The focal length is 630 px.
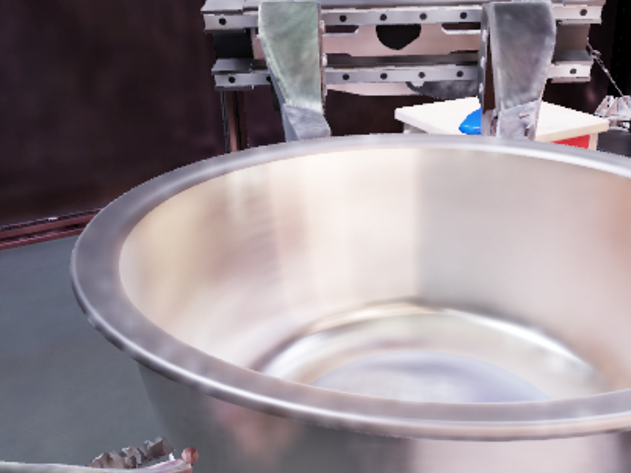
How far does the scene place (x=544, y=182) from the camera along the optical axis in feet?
0.51

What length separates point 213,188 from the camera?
0.15m

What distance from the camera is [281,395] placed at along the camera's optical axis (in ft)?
0.21

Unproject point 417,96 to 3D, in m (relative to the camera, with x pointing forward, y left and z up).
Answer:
(0.789, -0.130, 0.179)

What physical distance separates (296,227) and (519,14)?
0.343 feet

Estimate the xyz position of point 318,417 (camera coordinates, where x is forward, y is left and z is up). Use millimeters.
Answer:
(63, 0, -17)

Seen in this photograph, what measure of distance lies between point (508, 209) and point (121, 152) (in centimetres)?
57.1

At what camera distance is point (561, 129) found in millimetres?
541

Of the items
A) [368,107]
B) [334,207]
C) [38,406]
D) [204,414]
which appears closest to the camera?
[204,414]

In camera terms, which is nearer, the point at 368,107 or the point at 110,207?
the point at 110,207

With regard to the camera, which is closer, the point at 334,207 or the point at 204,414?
the point at 204,414

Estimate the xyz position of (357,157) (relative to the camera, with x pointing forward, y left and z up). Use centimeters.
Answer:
(16.6, -1.1, 2.1)

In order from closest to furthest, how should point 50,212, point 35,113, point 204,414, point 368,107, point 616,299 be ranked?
1. point 204,414
2. point 616,299
3. point 35,113
4. point 50,212
5. point 368,107

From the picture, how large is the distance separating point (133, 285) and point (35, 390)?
367 mm

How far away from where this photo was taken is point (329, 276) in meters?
0.17

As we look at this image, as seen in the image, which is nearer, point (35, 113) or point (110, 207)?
point (110, 207)

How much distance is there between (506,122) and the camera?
173mm

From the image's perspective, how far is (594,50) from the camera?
84.8 centimetres

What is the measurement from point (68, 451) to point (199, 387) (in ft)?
1.17

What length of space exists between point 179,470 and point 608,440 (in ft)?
0.15

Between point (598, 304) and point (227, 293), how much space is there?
0.09 metres

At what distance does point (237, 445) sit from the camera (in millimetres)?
80

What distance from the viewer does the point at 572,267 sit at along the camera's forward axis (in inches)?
6.01
